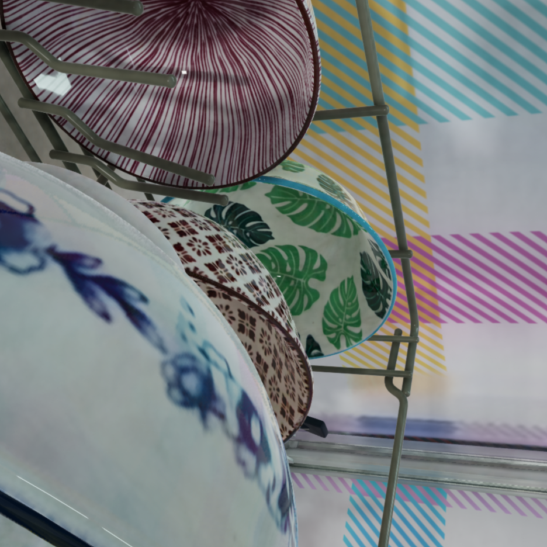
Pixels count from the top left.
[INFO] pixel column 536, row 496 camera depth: 573 millimetres
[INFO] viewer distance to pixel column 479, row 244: 452 millimetres
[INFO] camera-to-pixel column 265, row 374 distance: 240 millimetres
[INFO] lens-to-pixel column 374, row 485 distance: 630 millimetres
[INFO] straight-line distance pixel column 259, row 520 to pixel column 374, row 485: 598 millimetres
